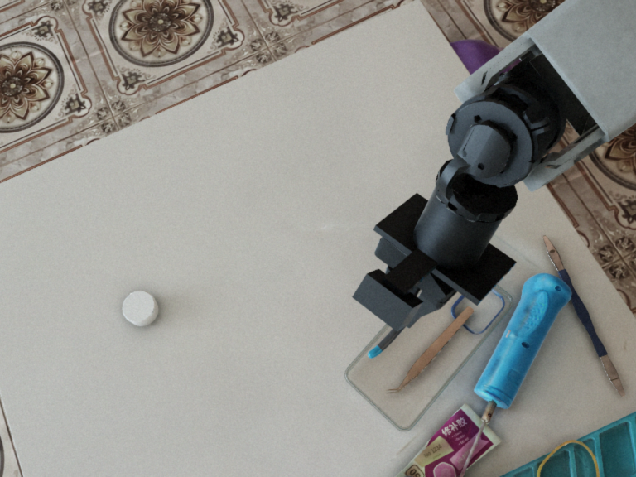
Query: how far away is the spot at pixel 44,449 from the camera in this shot
(in centimetres) Answer in a sentence.
Result: The depth of the spot at pixel 44,449 is 73.7 cm.
Query: How far away from the viewer does the blue electric glue remover at 502,363 sit? (in centimetres) Answer in a sentence.
Result: Measured from the camera, the blue electric glue remover at 502,363 is 69.7 cm away.
Query: checking depth order, the spot at pixel 486,248 or the spot at pixel 161,402 nearer the camera? Answer in a sentence.
Result: Of the spot at pixel 161,402 and the spot at pixel 486,248, the one nearer the lens is the spot at pixel 486,248.
Query: depth check: the spot at pixel 84,363 vs the spot at pixel 491,131, which is farther
Answer in a sentence.
Result: Of the spot at pixel 84,363 and the spot at pixel 491,131, the camera is farther from the spot at pixel 84,363.
Query: The blue electric glue remover at 502,363 from the spot at pixel 486,248, distance? (in centimetres) Answer in a sentence.
Result: Between the blue electric glue remover at 502,363 and the spot at pixel 486,248, the distance is 12.0 cm.
Query: What distance separates the metal tweezers at 431,354 from the camera? (in centimetres) Answer in a sentence.
Result: The camera is separated from the metal tweezers at 431,354 by 73.2 cm.
Query: need distance the metal tweezers at 431,354 to the spot at pixel 305,416
(in centimetres) Answer in a sentence.
Result: distance from the metal tweezers at 431,354 to the spot at pixel 305,416 is roughly 13.2 cm
Query: Is the spot at pixel 305,416 less than 40 cm from the camera? Answer yes or no.
Result: no
